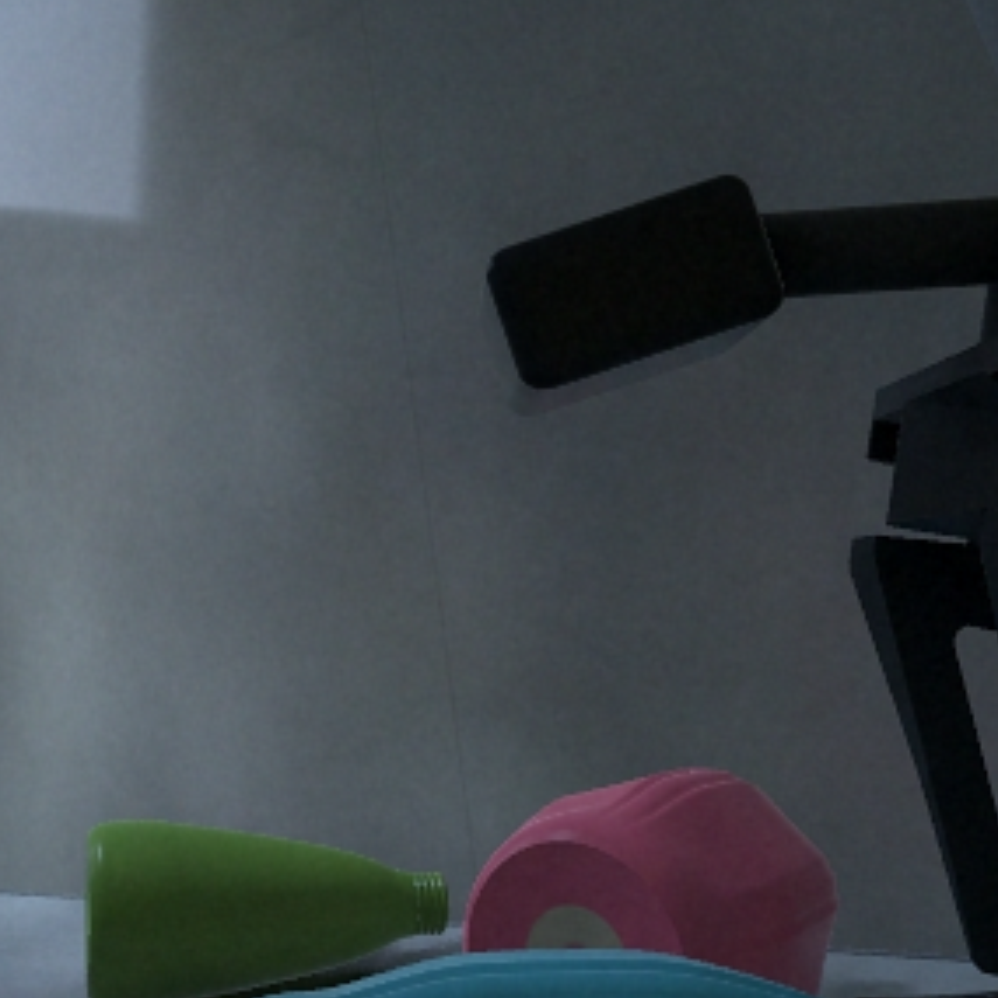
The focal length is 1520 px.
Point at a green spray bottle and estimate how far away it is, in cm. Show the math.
Position in the image: (162, 894)
Opposite edges: (84, 913), (447, 913)
Span in the image = 447 - 84 = 363 px
True span ≈ 14.5 cm
Depth = focal length × true span / span in the image = 1520 × 14.5 / 363 = 60.7 cm
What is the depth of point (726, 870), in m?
0.387
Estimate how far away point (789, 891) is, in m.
0.395
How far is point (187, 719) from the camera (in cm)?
78.1
